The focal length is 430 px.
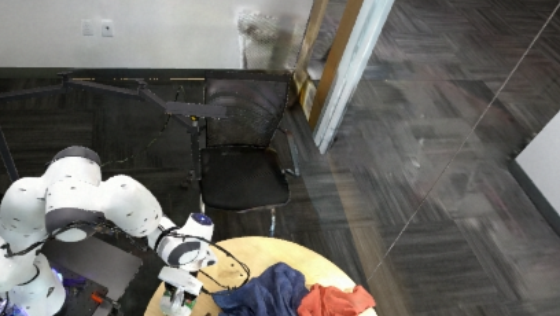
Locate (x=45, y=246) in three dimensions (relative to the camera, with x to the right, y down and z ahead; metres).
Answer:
(-0.853, 0.322, 1.494)

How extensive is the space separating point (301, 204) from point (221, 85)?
107.0 centimetres

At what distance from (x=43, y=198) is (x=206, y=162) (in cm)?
147.1

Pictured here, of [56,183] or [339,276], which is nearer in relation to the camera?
[56,183]

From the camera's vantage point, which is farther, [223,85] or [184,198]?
[184,198]

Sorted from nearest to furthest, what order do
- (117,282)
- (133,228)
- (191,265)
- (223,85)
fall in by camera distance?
1. (133,228)
2. (191,265)
3. (117,282)
4. (223,85)

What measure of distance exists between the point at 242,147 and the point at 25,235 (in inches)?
63.57

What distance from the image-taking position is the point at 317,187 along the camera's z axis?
10.050 ft

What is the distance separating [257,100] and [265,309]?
3.865 ft

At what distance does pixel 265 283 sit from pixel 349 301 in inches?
12.91

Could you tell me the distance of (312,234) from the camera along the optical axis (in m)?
2.778

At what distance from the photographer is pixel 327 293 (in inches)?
64.66

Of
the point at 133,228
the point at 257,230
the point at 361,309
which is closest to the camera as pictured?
the point at 133,228

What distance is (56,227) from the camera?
2.724ft

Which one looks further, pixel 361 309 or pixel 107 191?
pixel 361 309

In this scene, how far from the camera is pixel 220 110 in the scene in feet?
3.864

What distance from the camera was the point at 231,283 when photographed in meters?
1.640

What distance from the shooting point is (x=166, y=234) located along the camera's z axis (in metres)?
1.197

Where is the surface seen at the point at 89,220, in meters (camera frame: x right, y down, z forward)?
(-0.396, 0.130, 0.861)

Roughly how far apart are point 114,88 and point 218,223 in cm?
150.1

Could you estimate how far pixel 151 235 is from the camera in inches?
47.84

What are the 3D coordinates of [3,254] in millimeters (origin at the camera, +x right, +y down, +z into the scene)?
(-680, 238, 999)

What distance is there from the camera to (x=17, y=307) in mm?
1222
